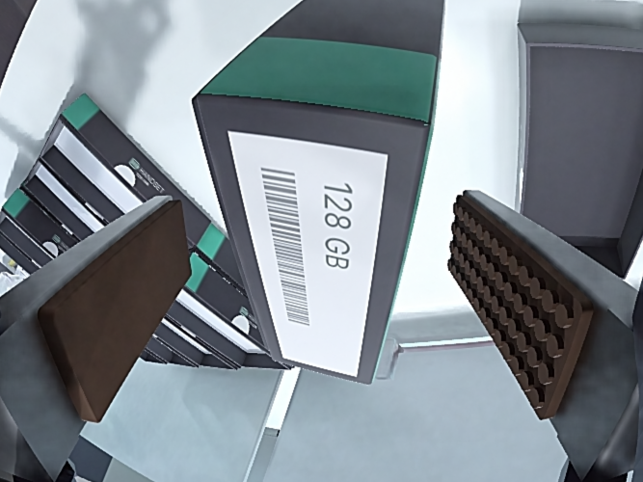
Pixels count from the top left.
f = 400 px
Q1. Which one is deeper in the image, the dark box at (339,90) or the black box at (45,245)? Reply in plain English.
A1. The black box is deeper.

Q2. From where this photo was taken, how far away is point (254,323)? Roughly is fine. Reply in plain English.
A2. It's 0.45 m away.

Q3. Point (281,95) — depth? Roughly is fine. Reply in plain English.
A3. 0.06 m or so.

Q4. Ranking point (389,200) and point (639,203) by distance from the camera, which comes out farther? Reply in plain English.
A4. It would be point (639,203).

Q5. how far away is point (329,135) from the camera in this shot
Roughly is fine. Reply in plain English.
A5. I'd estimate 0.06 m.

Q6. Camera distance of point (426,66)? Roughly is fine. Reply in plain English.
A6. 0.06 m.

